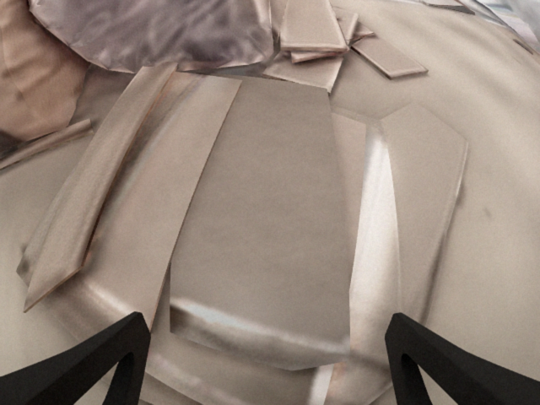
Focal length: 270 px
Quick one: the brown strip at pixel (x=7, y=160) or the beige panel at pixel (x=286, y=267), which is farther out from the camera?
Looks like the brown strip.

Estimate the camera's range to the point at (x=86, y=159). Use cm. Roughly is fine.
Around 14 cm.

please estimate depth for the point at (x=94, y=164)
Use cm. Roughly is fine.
Estimated at 13 cm.

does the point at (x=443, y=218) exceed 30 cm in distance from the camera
no

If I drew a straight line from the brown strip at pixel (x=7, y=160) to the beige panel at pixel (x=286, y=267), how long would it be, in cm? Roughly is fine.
Just about 29 cm.

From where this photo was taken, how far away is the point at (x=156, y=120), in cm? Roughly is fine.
Approximately 17 cm.

